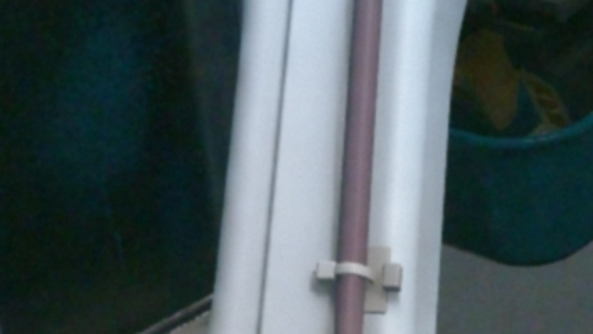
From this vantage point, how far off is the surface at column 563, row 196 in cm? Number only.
75.3
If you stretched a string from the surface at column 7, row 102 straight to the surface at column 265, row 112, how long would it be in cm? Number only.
27.4
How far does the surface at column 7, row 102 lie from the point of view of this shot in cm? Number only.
68.6
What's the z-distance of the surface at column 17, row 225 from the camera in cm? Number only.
70.7
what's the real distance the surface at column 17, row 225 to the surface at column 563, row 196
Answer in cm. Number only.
22.2
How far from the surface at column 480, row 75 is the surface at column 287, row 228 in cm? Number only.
44.2
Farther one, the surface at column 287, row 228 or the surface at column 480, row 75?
surface at column 480, row 75
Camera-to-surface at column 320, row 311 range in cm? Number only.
40.8
